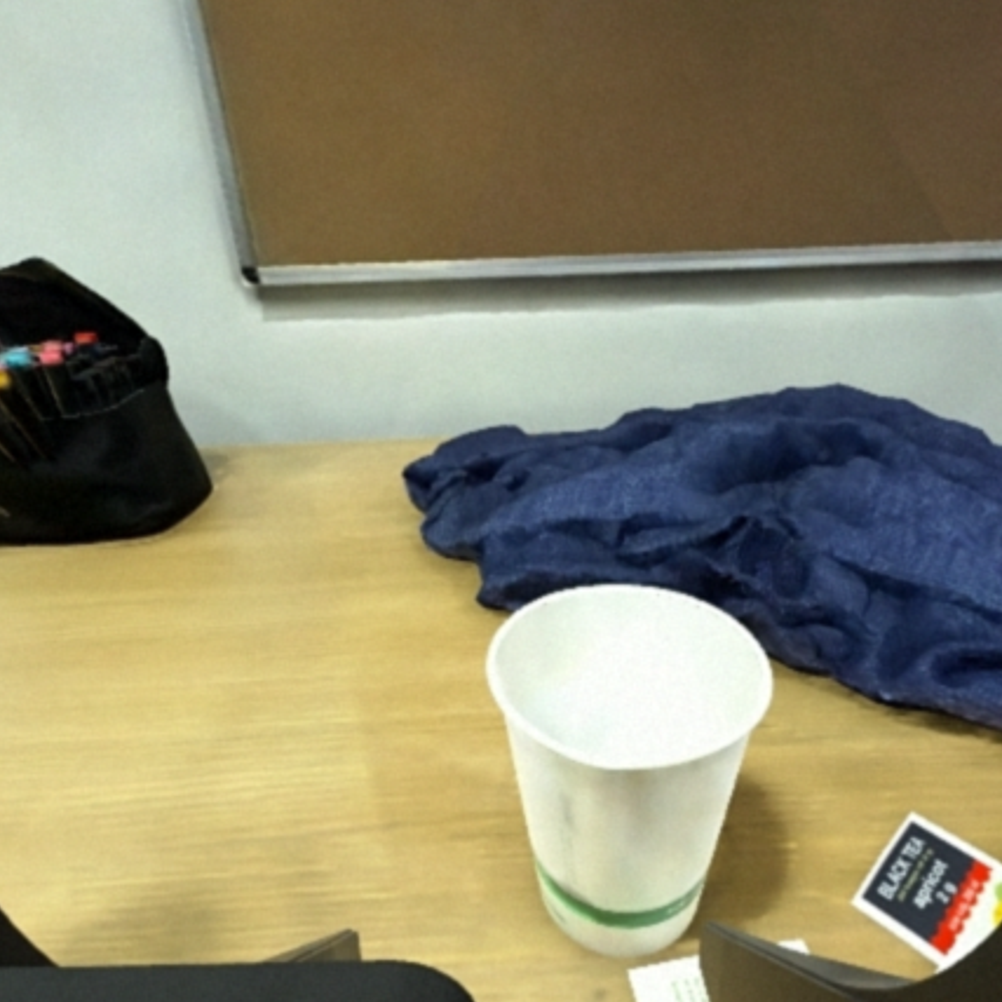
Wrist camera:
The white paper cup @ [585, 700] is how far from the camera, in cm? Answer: 25.7cm.
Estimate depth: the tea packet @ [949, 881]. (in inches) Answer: 9.5in.
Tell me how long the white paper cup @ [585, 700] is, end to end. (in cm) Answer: 11.9cm.
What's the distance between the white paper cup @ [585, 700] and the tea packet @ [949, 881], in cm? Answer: 15.3cm.
